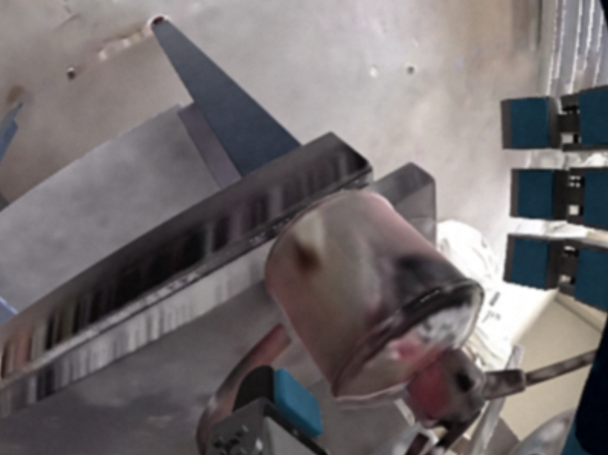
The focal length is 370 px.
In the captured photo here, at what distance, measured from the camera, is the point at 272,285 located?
17.4 cm

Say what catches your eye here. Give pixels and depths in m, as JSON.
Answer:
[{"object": "oil can", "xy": [358, 285], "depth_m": 0.133}]

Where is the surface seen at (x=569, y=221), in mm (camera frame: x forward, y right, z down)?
(141, 122, -1)

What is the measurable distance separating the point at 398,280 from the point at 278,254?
0.059 m

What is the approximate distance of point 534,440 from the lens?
21.1 cm

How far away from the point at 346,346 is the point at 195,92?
1.154ft

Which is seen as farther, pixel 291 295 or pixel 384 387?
pixel 291 295

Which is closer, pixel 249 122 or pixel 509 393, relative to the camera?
pixel 509 393

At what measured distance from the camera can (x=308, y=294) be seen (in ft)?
0.478

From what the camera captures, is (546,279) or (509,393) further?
(546,279)

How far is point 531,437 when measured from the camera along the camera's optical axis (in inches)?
8.52

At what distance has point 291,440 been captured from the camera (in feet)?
0.305

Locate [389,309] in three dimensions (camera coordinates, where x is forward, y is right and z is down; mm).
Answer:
(122, 29, 28)

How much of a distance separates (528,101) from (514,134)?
1.7 cm

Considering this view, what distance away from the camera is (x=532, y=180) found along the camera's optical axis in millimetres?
148

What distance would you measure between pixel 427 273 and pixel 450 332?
0.024m

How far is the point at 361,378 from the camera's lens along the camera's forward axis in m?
0.124

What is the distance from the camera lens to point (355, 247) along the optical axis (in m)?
0.143
